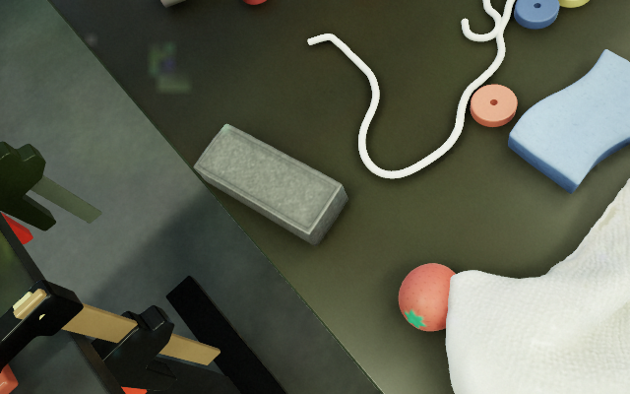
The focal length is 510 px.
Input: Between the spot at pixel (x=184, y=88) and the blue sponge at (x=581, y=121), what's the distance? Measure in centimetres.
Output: 36.3
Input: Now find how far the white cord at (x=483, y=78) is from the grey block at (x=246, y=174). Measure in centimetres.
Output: 21.8
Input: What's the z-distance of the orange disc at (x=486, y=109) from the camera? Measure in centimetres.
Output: 42.7
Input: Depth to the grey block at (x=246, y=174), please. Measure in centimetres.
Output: 43.0
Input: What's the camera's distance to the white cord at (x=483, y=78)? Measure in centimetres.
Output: 44.0
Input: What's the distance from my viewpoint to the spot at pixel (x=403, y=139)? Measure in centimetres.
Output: 44.5
